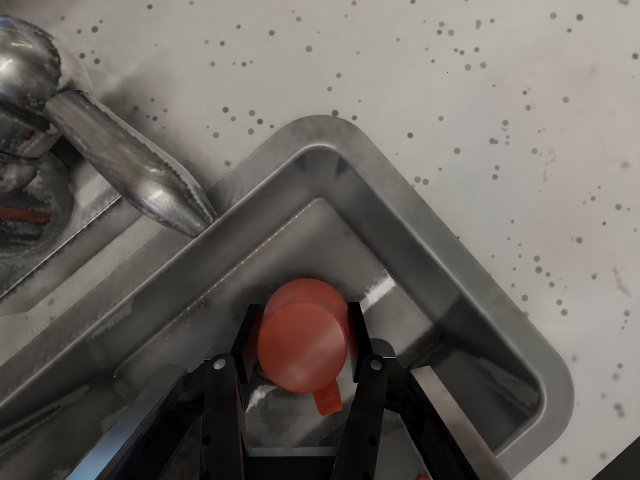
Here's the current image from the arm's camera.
Which object, the orange cup @ column 312, row 351 or pixel column 139, row 187, has more distance to the camera?

The orange cup @ column 312, row 351 is deeper.

Is pixel column 142, row 283 or the tap lever @ column 164, row 194 the nearer one?

It's the tap lever @ column 164, row 194.

How much is the distance from the tap lever @ column 164, row 194 to the orange cup @ column 312, row 351? Measure in mm.

I'd say 93 millimetres.

What distance separates pixel column 248, row 168 from the camera? Measure in mm.

About 107 millimetres.

So is pixel column 293, row 426 further from the camera than 69 millimetres, would you say?

Yes.

Can you tell how far pixel column 30, row 198 is from the camera? Measure in mm.

About 75 millimetres from the camera.

How far away does pixel column 318, row 477 sit from the point where this was shot? Measure in mm.

Close to 71 millimetres.

